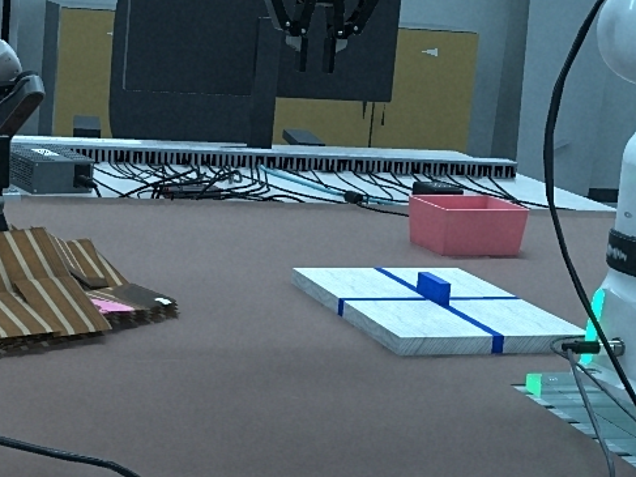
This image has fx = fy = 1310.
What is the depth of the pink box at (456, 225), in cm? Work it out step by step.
Physical size ≈ 17.0 cm
Opposite edges: (409, 225), (526, 225)
Apparent size = 526 - 409 = 117 px
Depth = focal length · physical size / apparent size = 1310 · 17.0 / 117 = 190.3 cm
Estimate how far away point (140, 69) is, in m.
2.73
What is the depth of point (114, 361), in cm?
130.3
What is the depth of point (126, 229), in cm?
192.5
